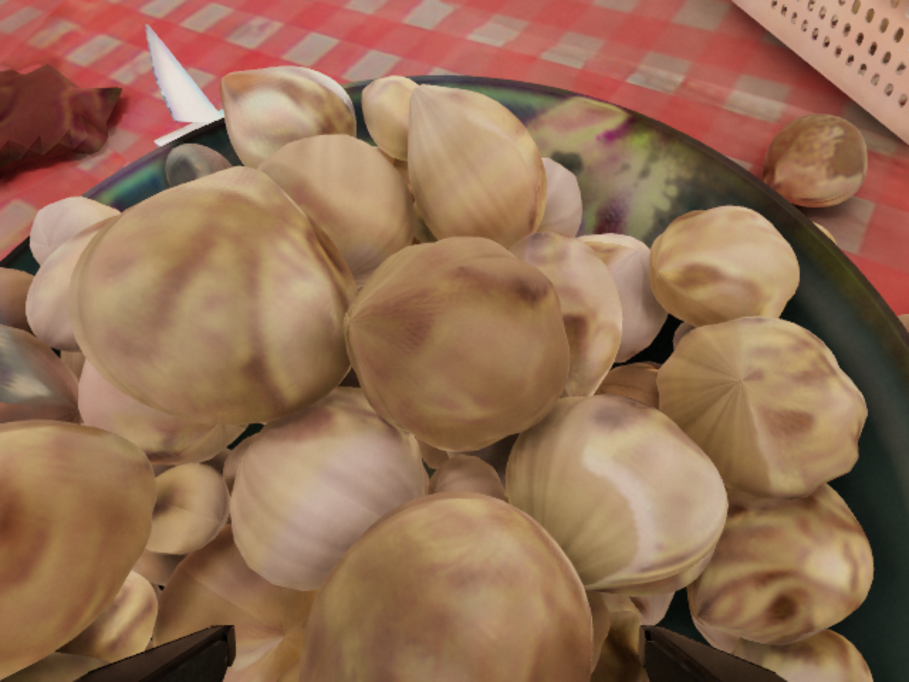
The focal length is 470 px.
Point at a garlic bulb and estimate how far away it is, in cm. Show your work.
Position in the image: (476, 161)
Edges: (407, 163), (545, 169)
Span in pixels = √((545 - 407)² + (169 - 163)²) = 138 px
Actual span ≈ 3.6 cm
Depth = focal length × actual span / span in pixels = 470 × 3.6 / 138 = 12.3 cm
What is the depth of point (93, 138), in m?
0.305
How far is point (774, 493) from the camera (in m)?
0.099
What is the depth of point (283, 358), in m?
0.082
